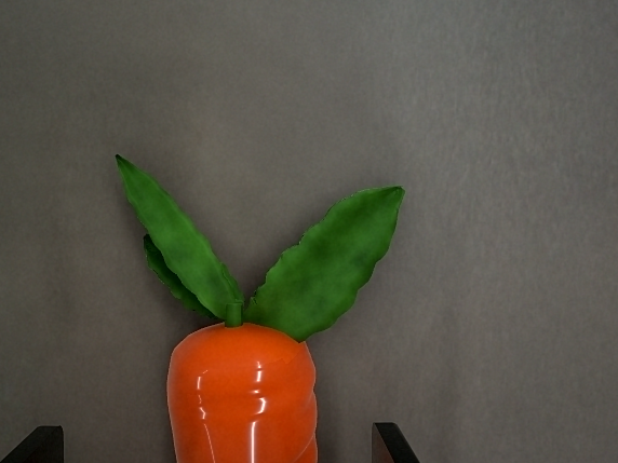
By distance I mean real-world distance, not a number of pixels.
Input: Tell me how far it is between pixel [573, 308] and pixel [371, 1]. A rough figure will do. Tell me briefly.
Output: Approximately 5 inches.
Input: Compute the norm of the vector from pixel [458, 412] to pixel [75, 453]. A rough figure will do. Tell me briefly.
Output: They're about 5 inches apart.
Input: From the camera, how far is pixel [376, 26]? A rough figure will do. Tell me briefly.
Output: That's 8 inches.
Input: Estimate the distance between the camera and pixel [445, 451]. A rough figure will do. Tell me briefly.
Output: Around 8 inches.
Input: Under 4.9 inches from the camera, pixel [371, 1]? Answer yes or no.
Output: No.
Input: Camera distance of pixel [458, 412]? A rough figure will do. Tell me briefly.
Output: 8 inches from the camera.
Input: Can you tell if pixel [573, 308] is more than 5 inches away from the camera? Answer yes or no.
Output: Yes.
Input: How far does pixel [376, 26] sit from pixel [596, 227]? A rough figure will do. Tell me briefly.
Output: roughly 4 inches
